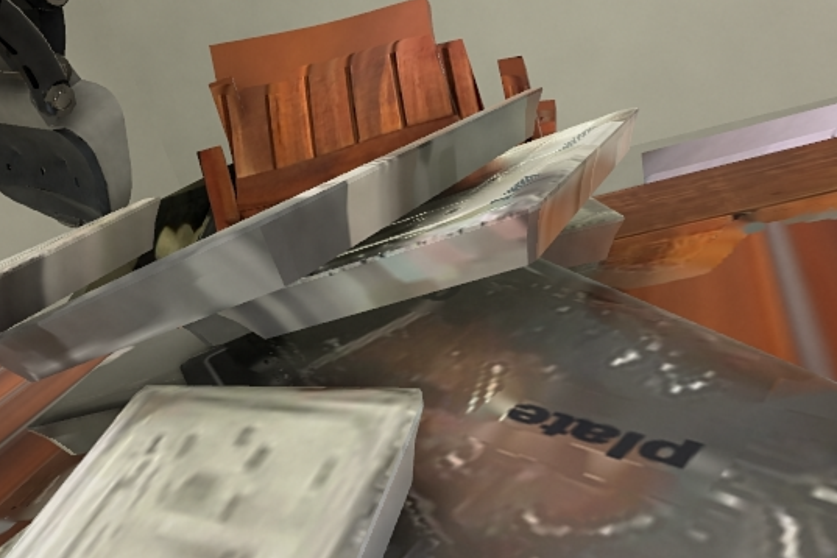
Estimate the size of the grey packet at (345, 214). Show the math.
True size ~ 13.4 cm
Opposite edges: (9, 370), (534, 128)
Apparent size = sqrt((534 - 9)**2 + (370 - 128)**2) = 578 px
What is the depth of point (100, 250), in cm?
18.5
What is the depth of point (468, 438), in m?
0.130
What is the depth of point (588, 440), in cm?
12.3
